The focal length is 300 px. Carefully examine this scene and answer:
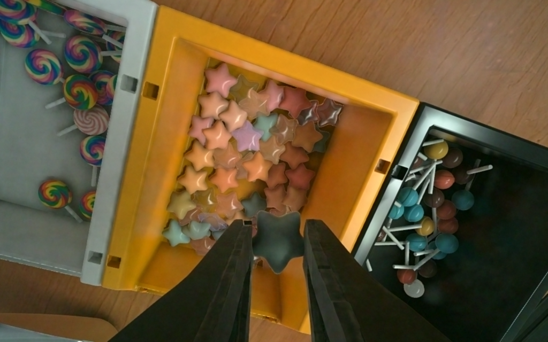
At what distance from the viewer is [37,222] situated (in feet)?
0.69

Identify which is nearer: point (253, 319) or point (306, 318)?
point (306, 318)

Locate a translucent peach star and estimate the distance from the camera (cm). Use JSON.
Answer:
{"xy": [252, 102], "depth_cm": 19.3}

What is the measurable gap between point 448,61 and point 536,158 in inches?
3.72

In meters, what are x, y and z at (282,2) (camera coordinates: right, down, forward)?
(0.005, -0.109, 0.194)

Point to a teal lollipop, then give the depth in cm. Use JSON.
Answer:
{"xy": [464, 197], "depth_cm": 22.3}

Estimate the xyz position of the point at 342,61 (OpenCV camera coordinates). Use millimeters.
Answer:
(47, -76, 206)

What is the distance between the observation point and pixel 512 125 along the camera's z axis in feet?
0.74

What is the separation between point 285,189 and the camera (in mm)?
226

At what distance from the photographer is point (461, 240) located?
23.0 cm

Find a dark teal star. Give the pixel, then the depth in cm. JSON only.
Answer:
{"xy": [282, 246], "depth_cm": 9.6}

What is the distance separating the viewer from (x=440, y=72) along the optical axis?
0.696 ft

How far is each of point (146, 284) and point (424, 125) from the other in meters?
0.19

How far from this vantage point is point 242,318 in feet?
0.28

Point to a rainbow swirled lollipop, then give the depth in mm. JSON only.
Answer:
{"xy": [75, 96], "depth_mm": 188}

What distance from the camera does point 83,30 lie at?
18.1 centimetres

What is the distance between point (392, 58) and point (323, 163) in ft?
0.28

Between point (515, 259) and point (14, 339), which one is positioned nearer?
point (515, 259)

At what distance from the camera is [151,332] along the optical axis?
4.8 cm

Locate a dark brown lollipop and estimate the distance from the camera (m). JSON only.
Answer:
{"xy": [438, 198], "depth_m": 0.219}

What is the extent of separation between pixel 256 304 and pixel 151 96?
0.499 ft
